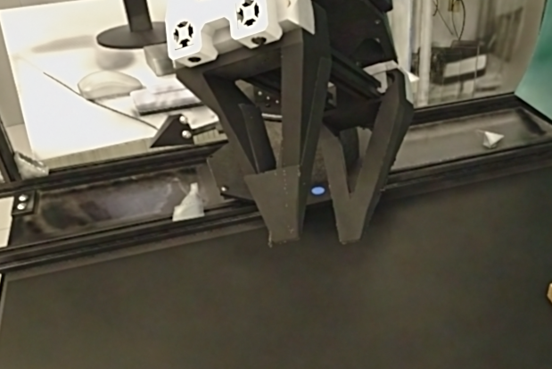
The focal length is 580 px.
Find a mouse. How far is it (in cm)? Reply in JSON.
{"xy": [89, 82], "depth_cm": 98.2}
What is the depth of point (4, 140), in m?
0.664
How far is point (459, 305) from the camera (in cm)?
52.2
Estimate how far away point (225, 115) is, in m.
0.236
